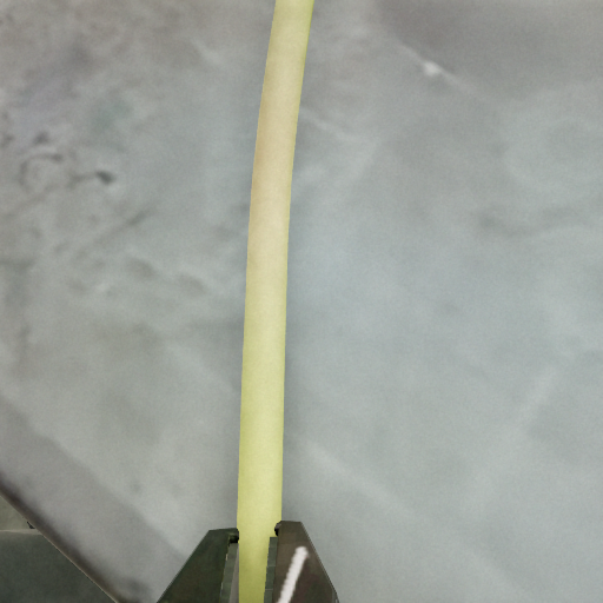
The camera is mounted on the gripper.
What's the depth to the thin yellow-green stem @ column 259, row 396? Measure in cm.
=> 10.6 centimeters.
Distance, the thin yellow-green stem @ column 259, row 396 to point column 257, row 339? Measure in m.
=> 0.009 meters.
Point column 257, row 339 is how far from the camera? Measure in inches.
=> 4.3 inches.
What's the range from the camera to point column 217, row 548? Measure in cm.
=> 9.9 centimeters.
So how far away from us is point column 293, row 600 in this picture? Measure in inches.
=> 3.3 inches.
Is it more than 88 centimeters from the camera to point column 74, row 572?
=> No.
